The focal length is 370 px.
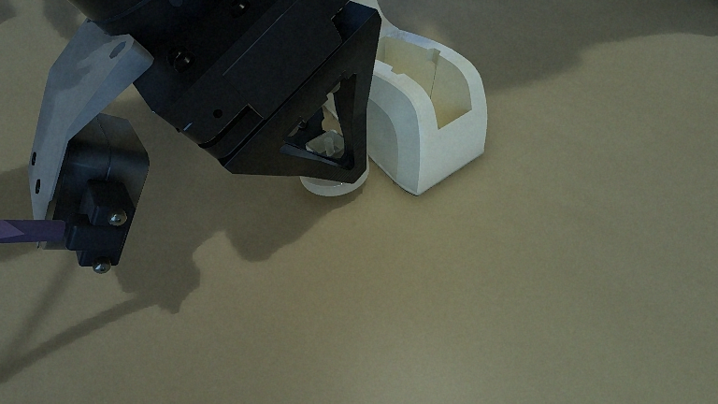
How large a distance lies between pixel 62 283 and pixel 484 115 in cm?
22.8

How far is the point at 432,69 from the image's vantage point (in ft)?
0.619

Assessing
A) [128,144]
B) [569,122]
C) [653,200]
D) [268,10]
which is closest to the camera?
[268,10]

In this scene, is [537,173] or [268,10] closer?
[268,10]

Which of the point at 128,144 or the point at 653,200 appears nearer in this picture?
the point at 128,144

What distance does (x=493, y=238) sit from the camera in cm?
18.8

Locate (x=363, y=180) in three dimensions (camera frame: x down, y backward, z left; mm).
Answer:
(-12, -195, -2)

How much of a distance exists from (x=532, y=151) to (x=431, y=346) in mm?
127

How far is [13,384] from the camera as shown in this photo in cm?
16.1

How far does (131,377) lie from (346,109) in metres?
0.149

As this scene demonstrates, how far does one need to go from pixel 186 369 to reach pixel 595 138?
24.9cm

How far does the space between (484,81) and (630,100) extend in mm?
90

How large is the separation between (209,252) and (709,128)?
0.967 feet

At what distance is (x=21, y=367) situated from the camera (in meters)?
0.164

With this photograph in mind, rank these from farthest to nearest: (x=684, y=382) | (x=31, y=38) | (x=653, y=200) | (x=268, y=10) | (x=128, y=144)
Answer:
(x=31, y=38) > (x=653, y=200) > (x=684, y=382) > (x=128, y=144) > (x=268, y=10)

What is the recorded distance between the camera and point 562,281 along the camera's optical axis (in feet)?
0.578

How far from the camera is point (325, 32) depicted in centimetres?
9.7

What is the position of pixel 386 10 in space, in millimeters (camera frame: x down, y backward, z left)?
(-147, -282, -21)

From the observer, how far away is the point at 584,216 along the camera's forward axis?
0.193 m

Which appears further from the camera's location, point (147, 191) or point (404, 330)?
point (147, 191)

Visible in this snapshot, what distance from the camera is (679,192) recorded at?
0.650 ft

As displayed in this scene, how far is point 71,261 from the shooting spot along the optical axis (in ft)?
0.617

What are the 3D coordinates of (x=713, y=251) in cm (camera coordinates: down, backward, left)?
(2.4, -18.2, -17.5)
